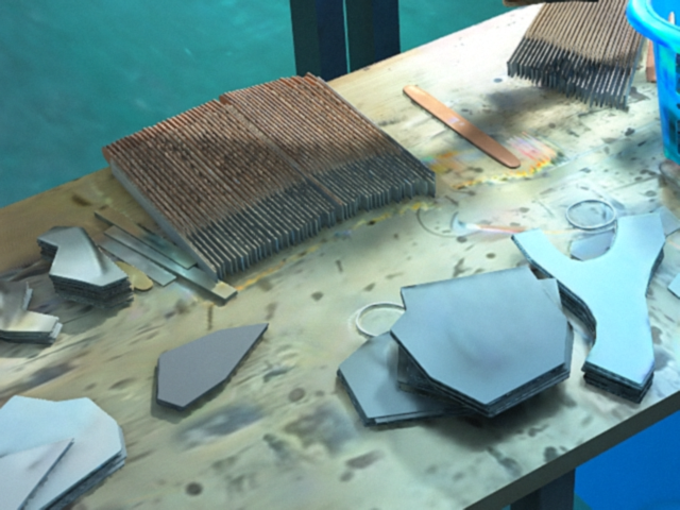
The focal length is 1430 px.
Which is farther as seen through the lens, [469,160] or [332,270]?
[469,160]

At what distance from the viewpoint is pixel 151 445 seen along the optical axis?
3.935 feet

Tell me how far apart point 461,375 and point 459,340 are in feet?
0.142

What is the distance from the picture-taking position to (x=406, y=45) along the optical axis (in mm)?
3493

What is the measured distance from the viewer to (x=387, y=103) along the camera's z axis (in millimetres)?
1593

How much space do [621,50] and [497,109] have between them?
16.5 cm

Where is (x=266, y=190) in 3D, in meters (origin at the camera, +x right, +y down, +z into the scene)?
(-0.074, -0.065, 1.442)

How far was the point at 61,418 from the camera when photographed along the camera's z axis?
1.211 metres

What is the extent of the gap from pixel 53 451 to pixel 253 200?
37.0 centimetres

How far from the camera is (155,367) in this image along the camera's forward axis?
127.6cm

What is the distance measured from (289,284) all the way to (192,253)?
3.99 inches

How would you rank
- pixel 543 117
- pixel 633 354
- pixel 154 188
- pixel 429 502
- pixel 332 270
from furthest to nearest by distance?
pixel 543 117 > pixel 154 188 > pixel 332 270 > pixel 633 354 > pixel 429 502

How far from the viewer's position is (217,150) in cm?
150.1

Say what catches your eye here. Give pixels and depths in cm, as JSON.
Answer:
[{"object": "flat strip", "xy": [165, 254], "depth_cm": 139.1}, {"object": "flat grey plate", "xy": [210, 355], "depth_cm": 127.0}]

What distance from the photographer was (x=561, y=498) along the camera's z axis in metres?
1.256

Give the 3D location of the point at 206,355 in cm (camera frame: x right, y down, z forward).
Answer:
(-11.8, 8.9, 127.1)

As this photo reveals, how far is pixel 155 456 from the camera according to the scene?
1.189 m

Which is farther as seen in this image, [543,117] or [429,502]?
[543,117]
